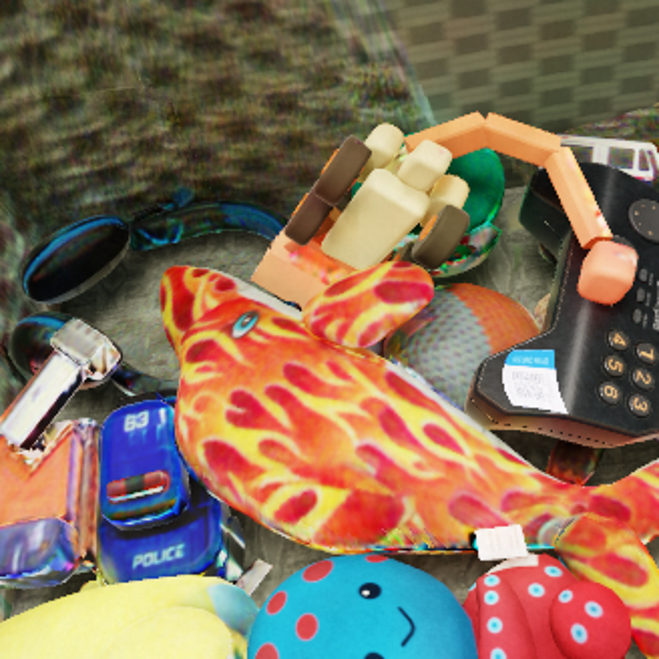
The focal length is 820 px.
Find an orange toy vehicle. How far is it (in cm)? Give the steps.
Position in the image: (57, 519)
Endpoints: (34, 588), (63, 325)
Span in pixels = √((63 − 34)² + (588 − 325)²) = 265 px
True span ≈ 12.0 cm
Distance from the camera = focal length × true span / span in pixels = 820 × 12.0 / 265 = 37.1 cm
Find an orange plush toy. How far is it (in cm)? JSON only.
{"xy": [298, 447], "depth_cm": 33.9}
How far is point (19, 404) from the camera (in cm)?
39.1
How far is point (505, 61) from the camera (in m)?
0.45
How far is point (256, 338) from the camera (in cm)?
37.7
